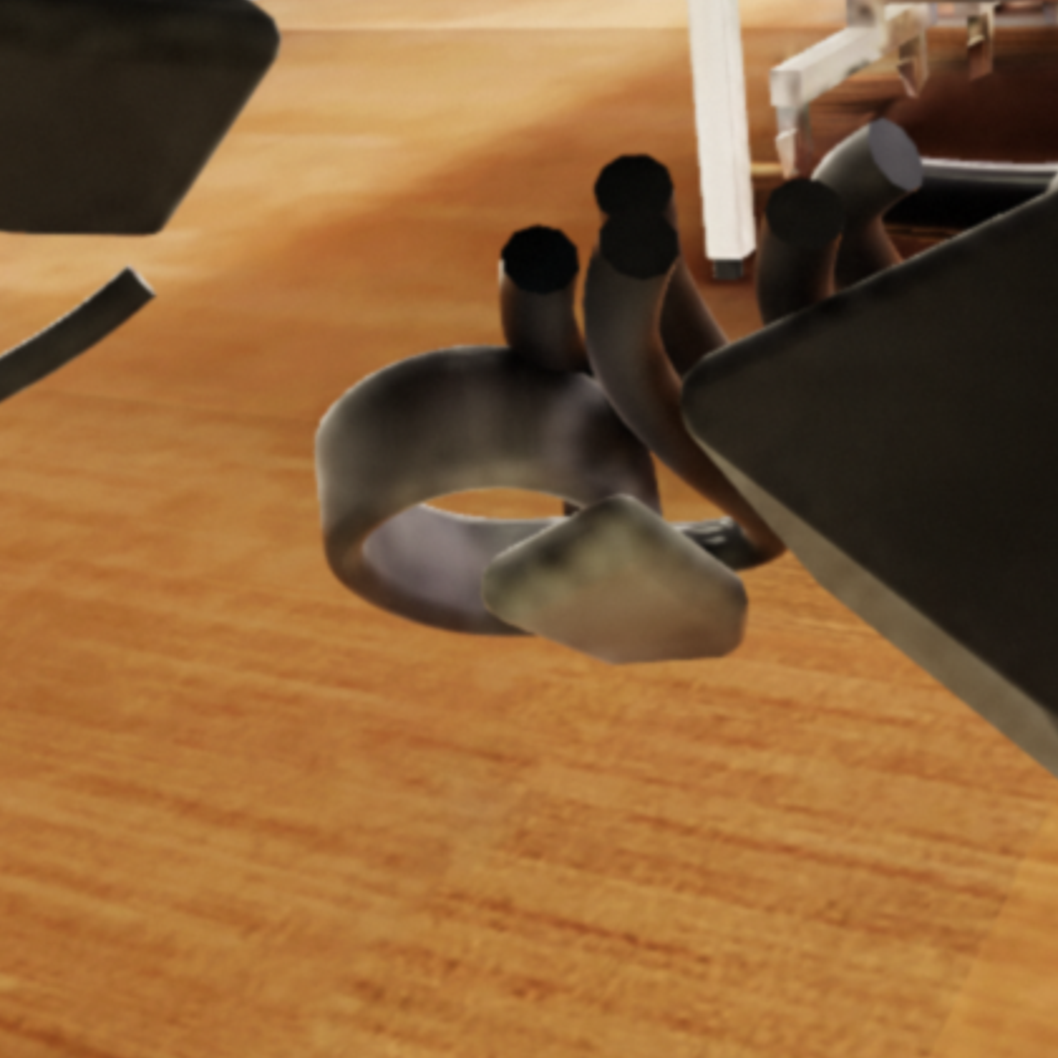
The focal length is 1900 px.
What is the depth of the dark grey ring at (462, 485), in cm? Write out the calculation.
Actual size: about 4.1 cm
Edges: (315, 456), (677, 529)
Apparent size = sqrt((677 - 315)^2 + (529 - 456)^2) = 369 px
Depth = focal length * actual size / apparent size = 1900 * 4.1 / 369 = 21.1 cm
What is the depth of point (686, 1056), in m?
1.09
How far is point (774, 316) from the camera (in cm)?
19.7
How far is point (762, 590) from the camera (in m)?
1.63
